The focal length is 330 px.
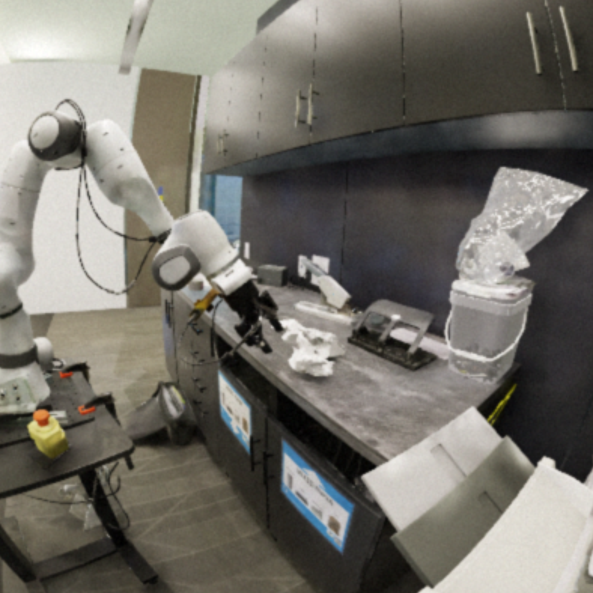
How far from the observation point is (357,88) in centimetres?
84.7

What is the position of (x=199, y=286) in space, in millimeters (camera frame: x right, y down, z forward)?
(-479, -43, 1558)

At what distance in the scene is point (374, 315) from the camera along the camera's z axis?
3.761 feet

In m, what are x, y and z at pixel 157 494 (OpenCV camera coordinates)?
(-0.652, 0.948, 1.249)

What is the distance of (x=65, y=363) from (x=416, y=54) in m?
1.446

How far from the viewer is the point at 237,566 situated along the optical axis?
36.98 inches

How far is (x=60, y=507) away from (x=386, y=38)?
2.209 m

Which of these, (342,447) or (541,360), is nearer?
(541,360)

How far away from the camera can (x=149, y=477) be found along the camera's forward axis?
134.3 centimetres

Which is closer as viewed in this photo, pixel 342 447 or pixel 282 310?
pixel 342 447

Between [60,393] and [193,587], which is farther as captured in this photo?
[193,587]

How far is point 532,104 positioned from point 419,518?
0.755 meters

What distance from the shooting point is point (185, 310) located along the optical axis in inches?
61.84

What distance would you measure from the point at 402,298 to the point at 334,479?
0.757m

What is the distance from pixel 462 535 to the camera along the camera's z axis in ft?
1.047

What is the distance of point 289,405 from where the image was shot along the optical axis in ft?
3.021

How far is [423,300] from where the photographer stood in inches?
44.53
